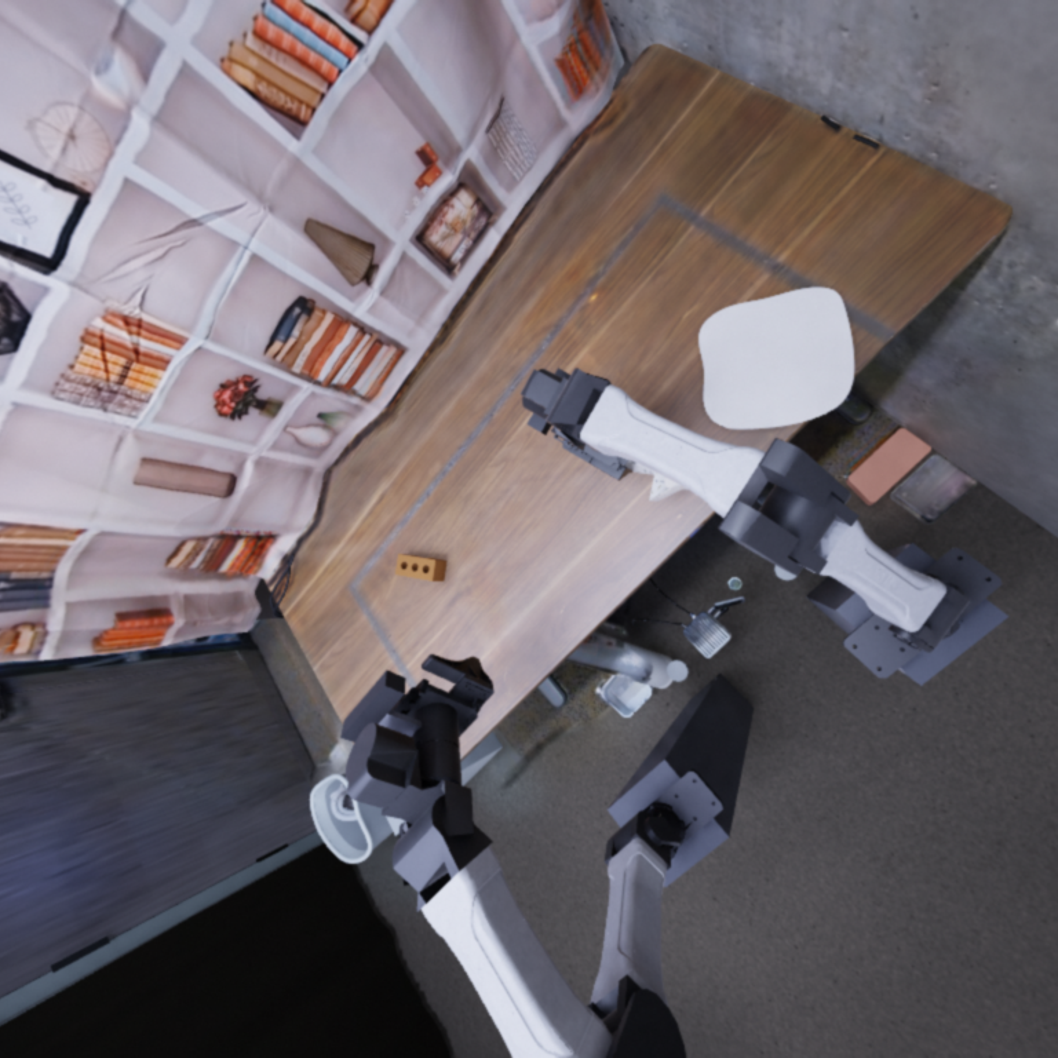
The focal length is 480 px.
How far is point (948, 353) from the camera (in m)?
1.02
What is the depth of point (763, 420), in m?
0.79
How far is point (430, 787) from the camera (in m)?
0.50
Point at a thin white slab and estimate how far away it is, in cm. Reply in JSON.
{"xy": [748, 376], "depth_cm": 80.2}
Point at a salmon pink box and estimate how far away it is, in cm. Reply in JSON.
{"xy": [885, 475], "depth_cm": 139.4}
